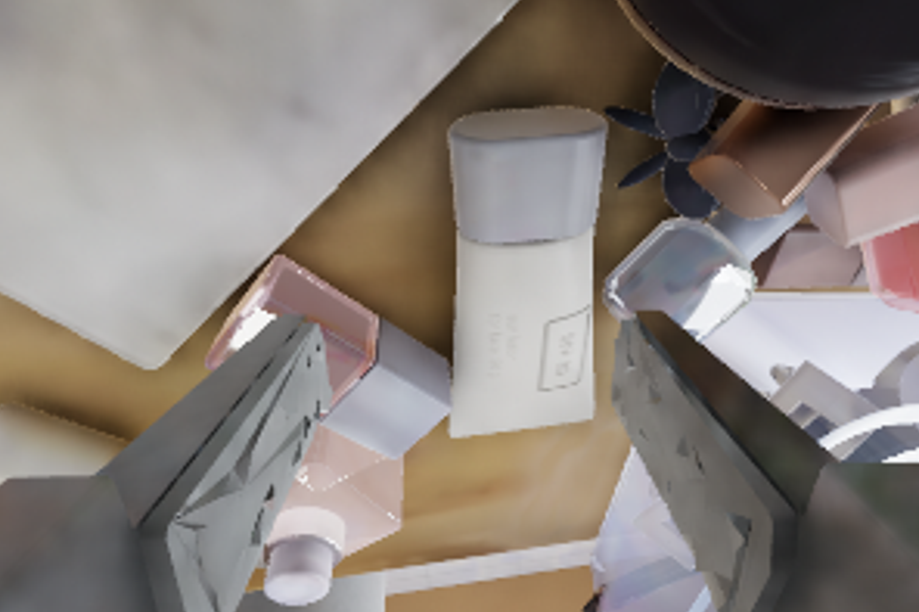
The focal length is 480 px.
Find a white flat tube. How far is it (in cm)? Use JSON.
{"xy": [504, 306], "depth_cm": 12.4}
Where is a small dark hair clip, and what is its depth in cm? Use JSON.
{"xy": [681, 116], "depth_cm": 10.5}
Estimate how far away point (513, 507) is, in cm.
20.8
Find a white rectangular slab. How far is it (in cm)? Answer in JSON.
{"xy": [253, 23], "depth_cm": 9.2}
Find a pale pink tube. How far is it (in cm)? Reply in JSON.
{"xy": [905, 150], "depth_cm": 9.2}
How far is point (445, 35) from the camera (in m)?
0.097
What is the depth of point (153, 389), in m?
0.150
